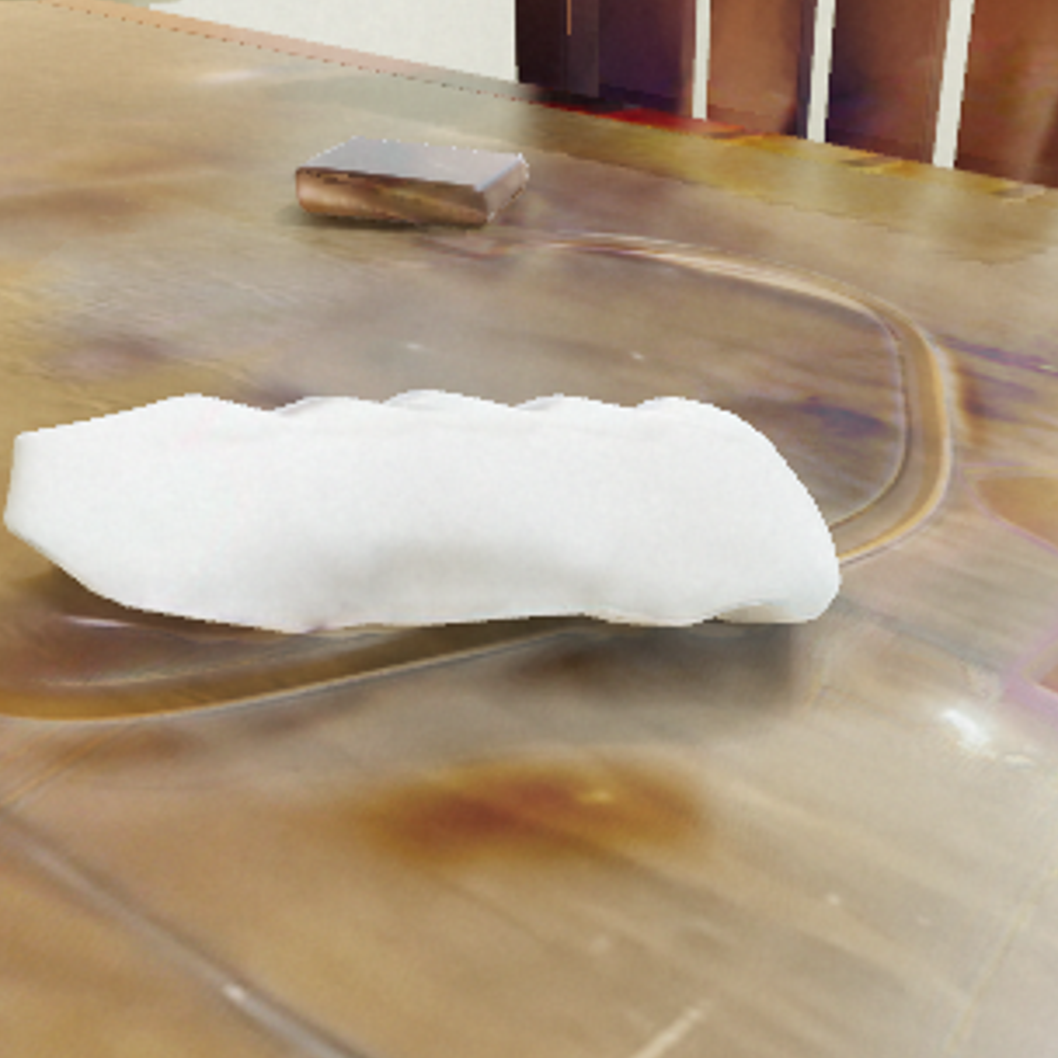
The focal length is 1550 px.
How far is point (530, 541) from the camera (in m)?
0.364
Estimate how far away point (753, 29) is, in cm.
89.2
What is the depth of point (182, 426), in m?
0.407
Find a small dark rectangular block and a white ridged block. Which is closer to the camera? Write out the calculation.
Small dark rectangular block: at (443, 182), depth ≈ 70.3 cm
White ridged block: at (468, 492), depth ≈ 37.2 cm
Compare the depths: 37.2 < 70.3
Closer: white ridged block
